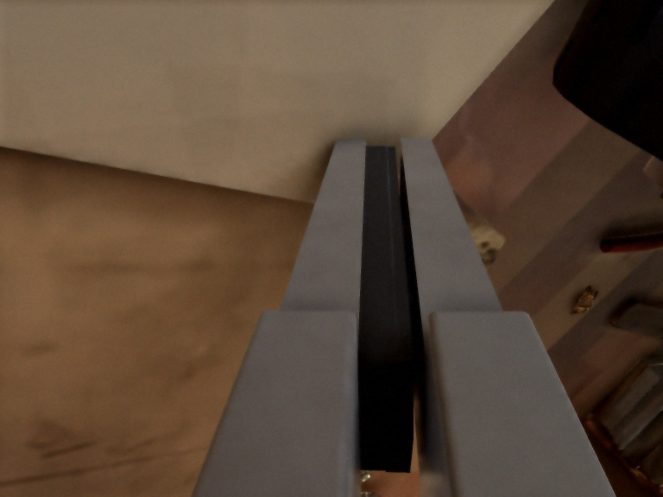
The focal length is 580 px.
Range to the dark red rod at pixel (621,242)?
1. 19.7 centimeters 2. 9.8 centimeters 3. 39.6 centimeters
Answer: 3
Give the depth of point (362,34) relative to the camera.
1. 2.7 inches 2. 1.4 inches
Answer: 1
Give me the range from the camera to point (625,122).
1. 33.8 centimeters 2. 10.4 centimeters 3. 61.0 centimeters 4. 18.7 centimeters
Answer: 4
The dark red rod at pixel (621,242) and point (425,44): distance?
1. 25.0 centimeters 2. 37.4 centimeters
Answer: 2
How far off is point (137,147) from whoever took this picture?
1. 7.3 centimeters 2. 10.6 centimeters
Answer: 1
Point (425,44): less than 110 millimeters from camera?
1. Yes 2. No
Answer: 1
